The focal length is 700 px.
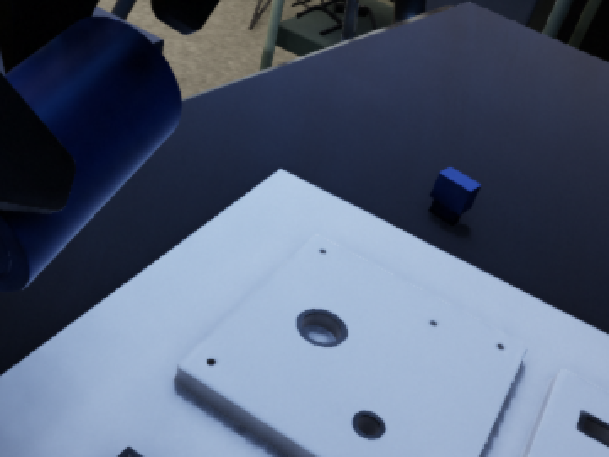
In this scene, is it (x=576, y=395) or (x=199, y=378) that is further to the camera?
(x=576, y=395)

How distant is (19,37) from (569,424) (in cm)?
24.0

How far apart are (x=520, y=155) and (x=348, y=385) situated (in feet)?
0.913

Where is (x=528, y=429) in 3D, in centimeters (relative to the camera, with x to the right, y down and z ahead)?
(9.0, 8.1, 28.2)

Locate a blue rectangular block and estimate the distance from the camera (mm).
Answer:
[452,186], 387 mm

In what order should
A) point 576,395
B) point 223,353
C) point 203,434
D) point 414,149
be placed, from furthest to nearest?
point 414,149
point 576,395
point 223,353
point 203,434

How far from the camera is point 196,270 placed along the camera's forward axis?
31.2 centimetres

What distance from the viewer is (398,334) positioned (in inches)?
11.65

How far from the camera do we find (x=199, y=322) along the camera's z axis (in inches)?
11.33

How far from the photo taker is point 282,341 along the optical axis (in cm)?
27.8

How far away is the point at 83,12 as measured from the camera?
0.192 meters

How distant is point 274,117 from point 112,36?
30.3cm

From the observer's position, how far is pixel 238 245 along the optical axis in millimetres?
333

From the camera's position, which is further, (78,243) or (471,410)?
(78,243)

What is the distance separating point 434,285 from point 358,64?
0.855 feet

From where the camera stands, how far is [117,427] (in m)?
0.240

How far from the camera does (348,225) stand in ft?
1.202

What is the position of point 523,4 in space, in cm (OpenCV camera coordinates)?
(39.0, -39.9, 127.0)
